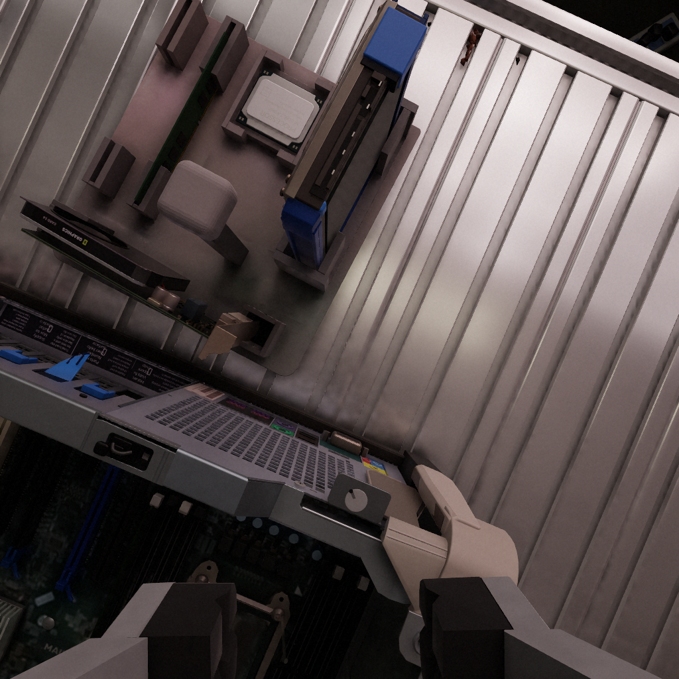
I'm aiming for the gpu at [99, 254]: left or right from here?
Left.
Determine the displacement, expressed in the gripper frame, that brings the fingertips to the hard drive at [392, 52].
27 mm to the right / 175 mm up / 131 mm forward.
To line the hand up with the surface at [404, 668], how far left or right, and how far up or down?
38 mm to the right / 124 mm down.
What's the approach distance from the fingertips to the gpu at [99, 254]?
Approx. 208 mm.
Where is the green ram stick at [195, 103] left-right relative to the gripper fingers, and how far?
97 mm to the left.
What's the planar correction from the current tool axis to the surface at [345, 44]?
12 mm to the right / 276 mm up.
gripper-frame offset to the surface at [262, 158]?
52 mm to the left / 185 mm up / 286 mm forward.
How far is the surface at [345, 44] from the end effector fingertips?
Approx. 402 mm.
